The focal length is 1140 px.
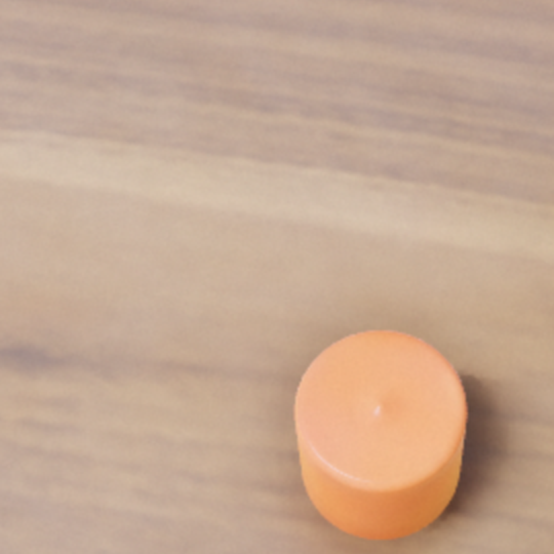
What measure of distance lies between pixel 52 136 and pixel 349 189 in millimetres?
62

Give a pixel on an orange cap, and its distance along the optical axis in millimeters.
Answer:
(353,413), 175 millimeters

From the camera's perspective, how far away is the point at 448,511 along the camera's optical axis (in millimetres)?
192

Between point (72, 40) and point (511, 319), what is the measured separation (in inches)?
4.45

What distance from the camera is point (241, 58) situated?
24.3 cm

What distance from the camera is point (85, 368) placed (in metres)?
0.211

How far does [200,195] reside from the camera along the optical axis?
0.743ft

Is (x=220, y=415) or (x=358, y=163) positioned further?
(x=358, y=163)

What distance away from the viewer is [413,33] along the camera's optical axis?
0.243 m

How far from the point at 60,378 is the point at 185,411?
0.024 metres

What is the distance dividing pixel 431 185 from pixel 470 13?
0.152 ft

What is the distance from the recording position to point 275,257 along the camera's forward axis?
0.218 m

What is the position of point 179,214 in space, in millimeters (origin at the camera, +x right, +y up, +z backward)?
(-19, 12, -225)

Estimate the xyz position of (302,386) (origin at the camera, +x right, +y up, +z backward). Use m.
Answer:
(0.004, -0.017, -0.178)

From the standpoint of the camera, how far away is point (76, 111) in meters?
0.239

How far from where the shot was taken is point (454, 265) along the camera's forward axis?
0.703 ft
